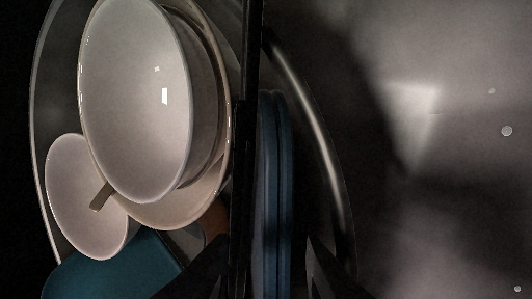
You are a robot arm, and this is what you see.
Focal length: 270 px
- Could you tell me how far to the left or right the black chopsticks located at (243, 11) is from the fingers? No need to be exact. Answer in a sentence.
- The side offset from the fingertips to the black chopsticks located at (243, 11) works out to 1 cm left.
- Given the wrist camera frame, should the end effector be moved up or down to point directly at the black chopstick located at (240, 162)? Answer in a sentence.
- To point right at the black chopstick located at (240, 162), the image-frame shift for the gripper is up.
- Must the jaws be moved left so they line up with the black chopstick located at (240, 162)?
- yes
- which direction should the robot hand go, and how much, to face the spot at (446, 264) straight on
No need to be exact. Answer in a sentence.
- The planar move that aligns the end effector with the spot at (446, 264) is 9 cm right and 4 cm down.
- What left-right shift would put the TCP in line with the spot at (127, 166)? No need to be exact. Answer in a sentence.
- The left-right offset of the spot at (127, 166) with respect to the end effector is 10 cm left.
